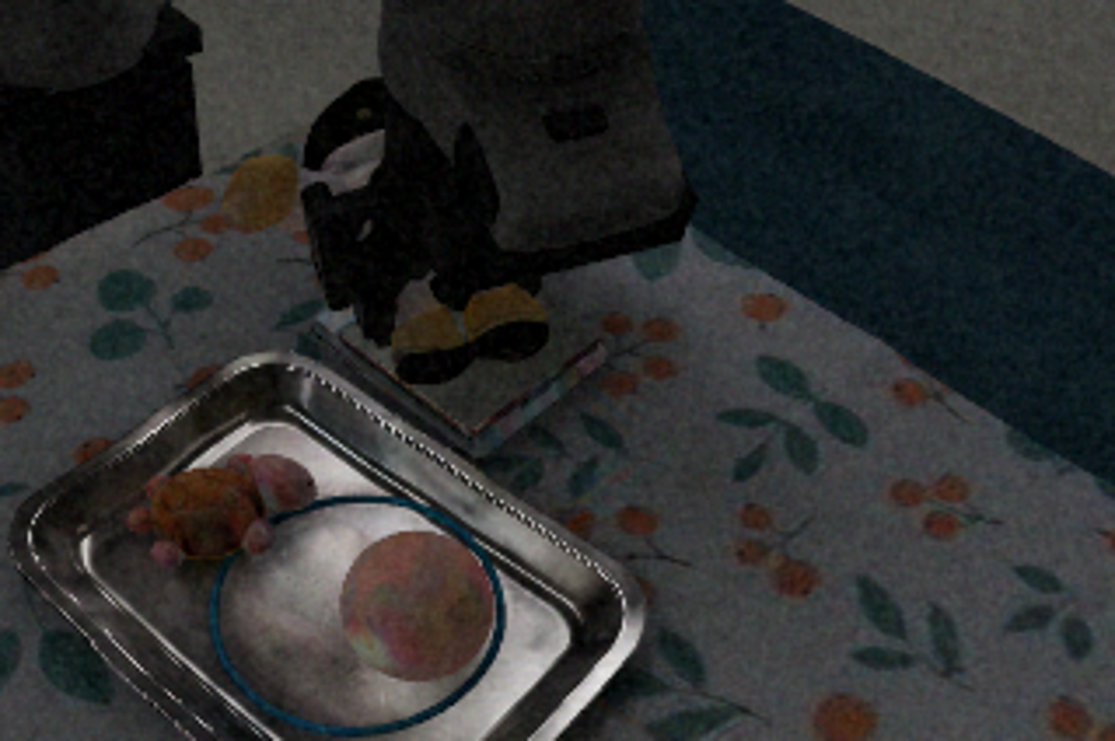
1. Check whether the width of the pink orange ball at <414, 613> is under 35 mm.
No
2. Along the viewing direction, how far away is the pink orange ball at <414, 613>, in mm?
486 mm
